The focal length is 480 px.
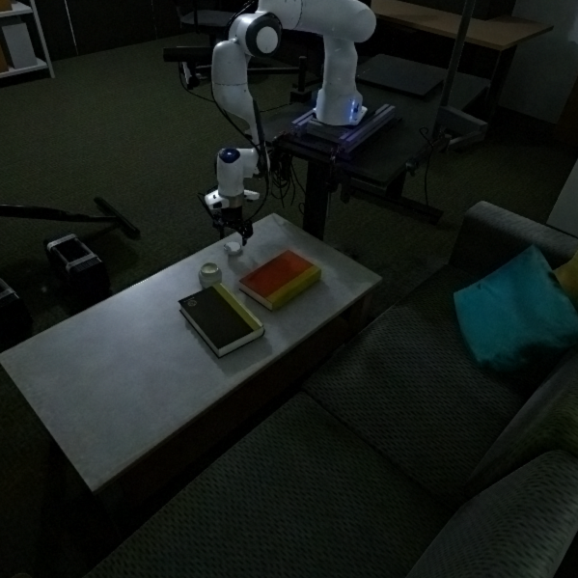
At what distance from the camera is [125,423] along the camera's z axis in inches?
48.07

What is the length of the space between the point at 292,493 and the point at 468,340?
689 millimetres

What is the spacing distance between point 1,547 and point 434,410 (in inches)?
52.16

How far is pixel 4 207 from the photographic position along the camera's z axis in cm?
217.9

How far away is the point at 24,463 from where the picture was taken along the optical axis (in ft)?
5.203

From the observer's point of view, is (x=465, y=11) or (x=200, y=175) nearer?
(x=465, y=11)

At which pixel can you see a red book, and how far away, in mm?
(273,283), 1584 mm

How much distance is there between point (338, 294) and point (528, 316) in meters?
0.573

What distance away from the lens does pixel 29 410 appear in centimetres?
173.6

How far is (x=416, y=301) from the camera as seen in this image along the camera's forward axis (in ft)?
5.374

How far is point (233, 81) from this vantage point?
1455 millimetres

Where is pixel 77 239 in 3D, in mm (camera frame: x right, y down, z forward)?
(-989, -230, 2234)

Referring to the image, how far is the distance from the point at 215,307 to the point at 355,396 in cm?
50.0

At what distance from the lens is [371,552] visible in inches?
42.70

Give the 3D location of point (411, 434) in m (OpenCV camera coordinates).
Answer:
(0.332, 0.395, 1.301)

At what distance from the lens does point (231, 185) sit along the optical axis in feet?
5.127

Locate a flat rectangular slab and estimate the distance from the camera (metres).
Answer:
(390, 75), 2.282 metres

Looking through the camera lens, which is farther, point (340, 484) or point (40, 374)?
point (40, 374)

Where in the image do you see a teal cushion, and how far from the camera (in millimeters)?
(525, 318), 1346 millimeters

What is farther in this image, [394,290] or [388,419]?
[394,290]
